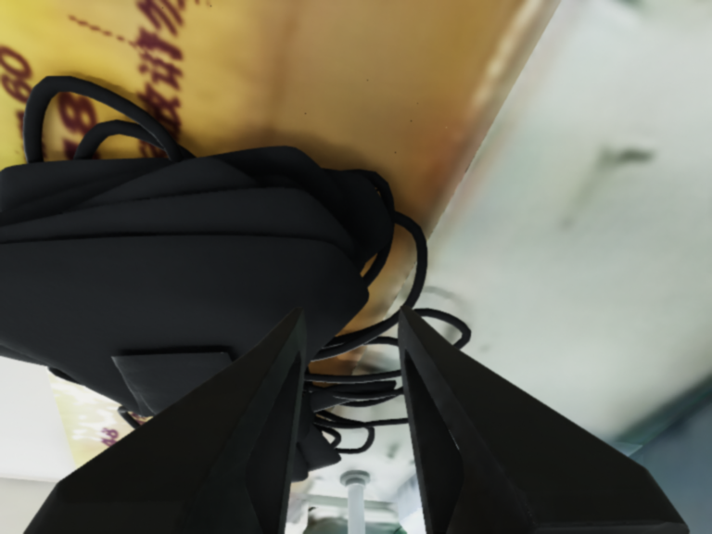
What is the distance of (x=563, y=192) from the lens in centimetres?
15.9

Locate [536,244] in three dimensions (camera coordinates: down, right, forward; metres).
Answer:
(-0.012, 0.096, 0.175)

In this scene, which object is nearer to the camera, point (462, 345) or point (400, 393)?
point (462, 345)

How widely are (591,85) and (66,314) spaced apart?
22.5cm

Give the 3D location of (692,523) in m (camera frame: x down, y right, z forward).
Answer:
(0.177, 0.232, 0.228)

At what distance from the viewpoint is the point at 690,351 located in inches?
9.05

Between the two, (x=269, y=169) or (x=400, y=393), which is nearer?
(x=269, y=169)

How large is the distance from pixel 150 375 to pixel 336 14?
0.507 ft

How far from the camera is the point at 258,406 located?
63 mm

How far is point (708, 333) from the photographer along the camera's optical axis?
219mm

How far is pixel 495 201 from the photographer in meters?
0.16

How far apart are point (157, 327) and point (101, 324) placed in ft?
0.07

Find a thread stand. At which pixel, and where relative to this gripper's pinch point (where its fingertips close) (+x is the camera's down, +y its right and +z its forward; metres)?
(357, 520), offset (0.205, 0.003, 0.176)

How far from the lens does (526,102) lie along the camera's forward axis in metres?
0.14

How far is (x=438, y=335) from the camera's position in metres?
0.09

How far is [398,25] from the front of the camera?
111 mm

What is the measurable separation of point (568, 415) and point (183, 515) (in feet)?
1.05

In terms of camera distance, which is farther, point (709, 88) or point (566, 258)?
point (566, 258)
